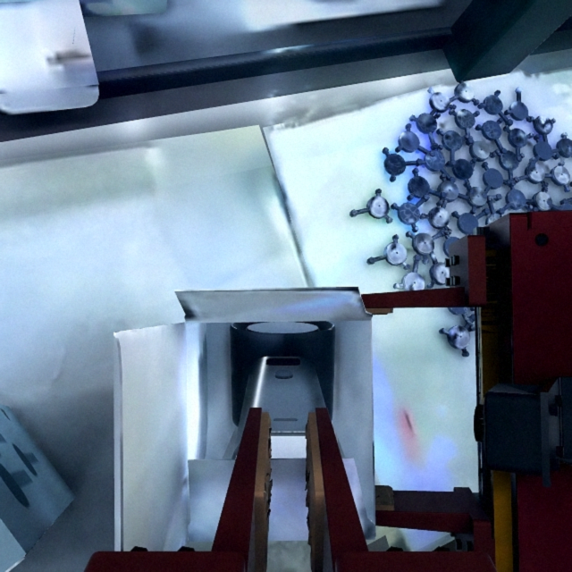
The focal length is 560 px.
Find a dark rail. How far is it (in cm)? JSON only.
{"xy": [177, 77], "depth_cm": 41.3}
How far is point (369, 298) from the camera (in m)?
0.208
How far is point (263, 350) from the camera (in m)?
0.289
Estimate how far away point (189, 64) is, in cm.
41.2
